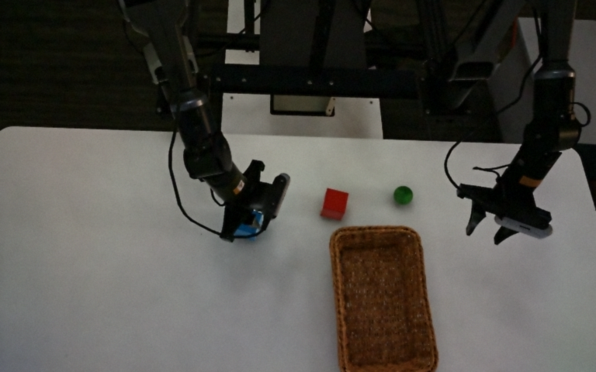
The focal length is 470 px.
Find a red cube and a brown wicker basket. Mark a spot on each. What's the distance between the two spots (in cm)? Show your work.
Red cube: pixel (337, 212), depth ≈ 100.4 cm
Brown wicker basket: pixel (408, 292), depth ≈ 96.2 cm
Offset across the image ≈ 21.7 cm
Depth offset = 100.4 - 96.2 = 4.2 cm
Distance = √(offset across the image² + depth offset²) = √(21.7² + 4.2²) = 22.1 cm
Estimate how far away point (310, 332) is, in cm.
93.8
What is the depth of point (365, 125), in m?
1.467
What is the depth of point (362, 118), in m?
1.477
